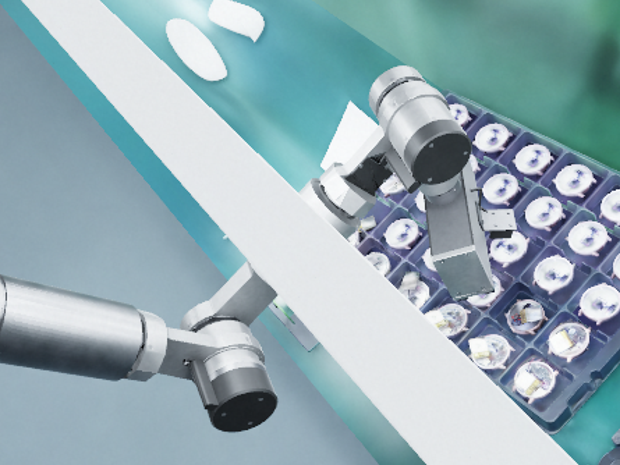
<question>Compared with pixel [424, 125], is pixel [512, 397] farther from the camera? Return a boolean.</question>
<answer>True</answer>
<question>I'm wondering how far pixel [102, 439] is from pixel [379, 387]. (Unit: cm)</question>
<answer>193.4 centimetres or so.</answer>
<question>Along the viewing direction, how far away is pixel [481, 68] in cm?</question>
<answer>About 122.5 centimetres from the camera.</answer>
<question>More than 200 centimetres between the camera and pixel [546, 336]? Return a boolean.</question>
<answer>False</answer>
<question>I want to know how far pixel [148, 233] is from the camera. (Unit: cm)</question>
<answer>249.3 centimetres.</answer>
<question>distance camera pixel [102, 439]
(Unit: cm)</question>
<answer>Looks like 212.1 centimetres.</answer>
